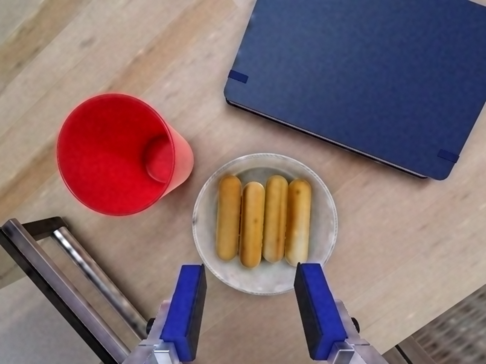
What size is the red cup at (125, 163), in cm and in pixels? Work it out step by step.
True span ~ 7.7 cm
Opposite edges: (72, 110), (160, 198)
Span in pixels = sqrt((160 - 72)**2 + (198 - 110)**2) = 124 px
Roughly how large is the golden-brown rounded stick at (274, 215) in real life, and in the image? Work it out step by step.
True span ~ 7.2 cm
Opposite edges: (272, 262), (277, 175)
Span in pixels = sqrt((277 - 272)**2 + (262 - 175)**2) = 87 px
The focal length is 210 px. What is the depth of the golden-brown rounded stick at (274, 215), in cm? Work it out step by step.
Depth = focal length * true span / span in pixels = 210 * 7.2 / 87 = 17.4 cm
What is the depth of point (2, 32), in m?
0.213
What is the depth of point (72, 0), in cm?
20.7
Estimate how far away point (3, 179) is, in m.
0.225
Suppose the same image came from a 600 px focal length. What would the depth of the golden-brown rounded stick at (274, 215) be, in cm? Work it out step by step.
Depth = focal length * true span / span in pixels = 600 * 7.2 / 87 = 49.7 cm
